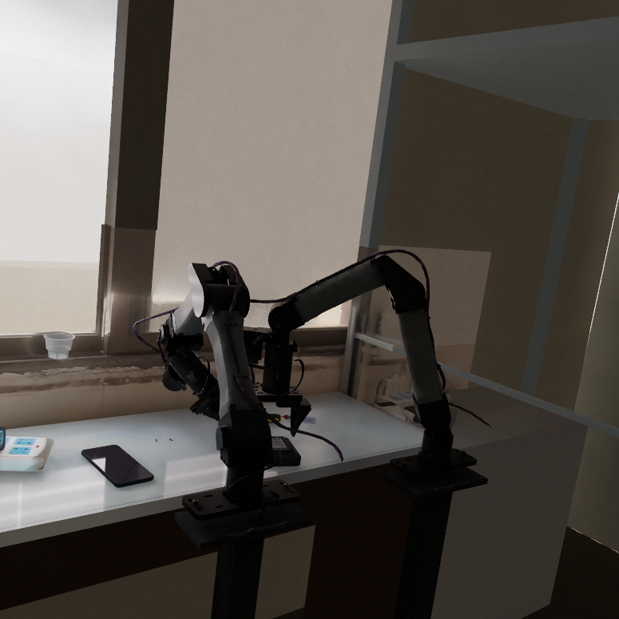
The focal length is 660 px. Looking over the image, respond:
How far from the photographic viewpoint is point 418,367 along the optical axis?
52.28 inches

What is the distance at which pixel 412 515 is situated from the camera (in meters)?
1.406

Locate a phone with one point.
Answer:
[110,456]

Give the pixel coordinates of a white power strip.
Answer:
(18, 455)

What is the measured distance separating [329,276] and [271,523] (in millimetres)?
486

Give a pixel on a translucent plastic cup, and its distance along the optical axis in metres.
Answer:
(56, 351), 1.443 metres

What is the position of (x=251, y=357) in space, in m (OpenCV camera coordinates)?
(-0.116, 0.096, 1.320)

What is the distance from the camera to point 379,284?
1.294 meters

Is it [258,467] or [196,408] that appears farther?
[196,408]

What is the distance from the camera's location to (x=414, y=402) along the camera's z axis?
137.0 centimetres

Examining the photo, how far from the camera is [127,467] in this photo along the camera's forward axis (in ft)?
4.044

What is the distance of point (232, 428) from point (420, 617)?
679 millimetres

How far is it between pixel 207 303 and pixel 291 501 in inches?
14.99

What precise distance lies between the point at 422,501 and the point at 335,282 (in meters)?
0.500

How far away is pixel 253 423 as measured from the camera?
1.110 meters

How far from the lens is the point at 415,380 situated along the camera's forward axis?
4.377 ft

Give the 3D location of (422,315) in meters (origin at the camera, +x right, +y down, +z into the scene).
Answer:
(0.222, 0.011, 1.302)

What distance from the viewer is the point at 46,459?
119.1cm

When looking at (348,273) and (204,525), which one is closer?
(204,525)

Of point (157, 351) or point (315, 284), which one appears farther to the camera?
point (157, 351)
